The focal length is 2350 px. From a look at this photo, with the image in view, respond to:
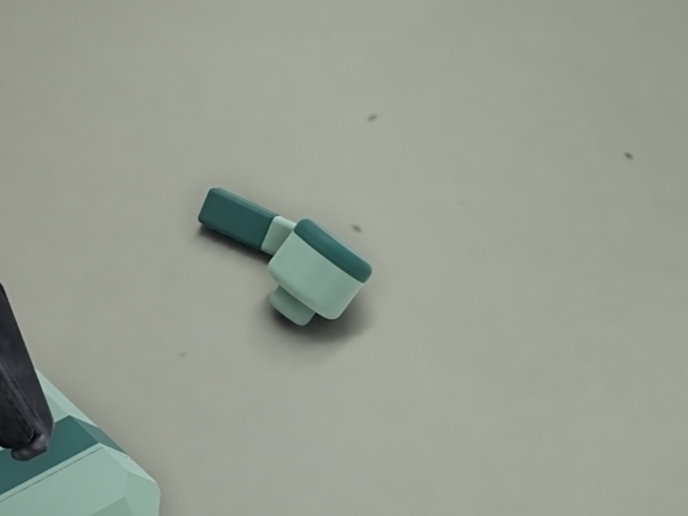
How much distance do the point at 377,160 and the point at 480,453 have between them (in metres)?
0.068

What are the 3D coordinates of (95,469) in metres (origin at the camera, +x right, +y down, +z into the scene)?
(-0.033, 0.028, 0.308)

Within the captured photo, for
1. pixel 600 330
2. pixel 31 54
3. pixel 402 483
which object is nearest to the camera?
pixel 402 483

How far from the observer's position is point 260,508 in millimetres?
337

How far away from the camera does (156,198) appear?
384mm

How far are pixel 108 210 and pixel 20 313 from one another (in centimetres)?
2.9

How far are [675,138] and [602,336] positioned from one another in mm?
58

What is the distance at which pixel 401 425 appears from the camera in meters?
0.355

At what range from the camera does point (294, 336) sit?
0.366 metres

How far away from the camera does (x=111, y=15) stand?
0.420 m

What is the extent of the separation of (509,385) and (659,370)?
26mm

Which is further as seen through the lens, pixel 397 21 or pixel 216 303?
pixel 397 21

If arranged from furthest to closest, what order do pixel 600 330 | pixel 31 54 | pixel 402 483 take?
1. pixel 31 54
2. pixel 600 330
3. pixel 402 483

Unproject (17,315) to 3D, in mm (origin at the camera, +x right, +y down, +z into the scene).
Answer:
(-50, 9, 358)

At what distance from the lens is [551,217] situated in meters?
0.399

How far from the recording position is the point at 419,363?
366 mm

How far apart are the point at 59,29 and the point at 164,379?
87 millimetres

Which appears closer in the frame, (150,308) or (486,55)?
(150,308)

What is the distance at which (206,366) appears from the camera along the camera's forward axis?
35.7 cm

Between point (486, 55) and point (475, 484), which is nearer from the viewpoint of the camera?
point (475, 484)

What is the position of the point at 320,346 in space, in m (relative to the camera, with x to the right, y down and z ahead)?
(-0.004, 0.014, 0.365)

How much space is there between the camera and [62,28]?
0.414 metres
